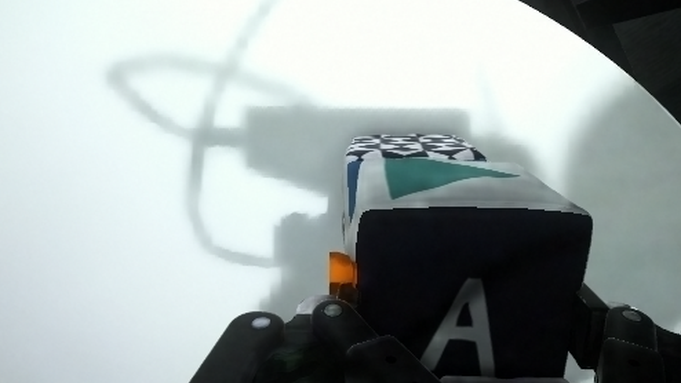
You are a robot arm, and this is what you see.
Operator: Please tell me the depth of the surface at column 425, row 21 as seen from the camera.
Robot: 0.267 m
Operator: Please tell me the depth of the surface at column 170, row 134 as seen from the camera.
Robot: 0.305 m
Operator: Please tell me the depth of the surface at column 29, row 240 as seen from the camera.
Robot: 0.337 m
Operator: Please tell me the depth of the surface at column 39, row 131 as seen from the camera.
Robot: 0.314 m
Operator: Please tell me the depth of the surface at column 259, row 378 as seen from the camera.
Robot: 0.108 m
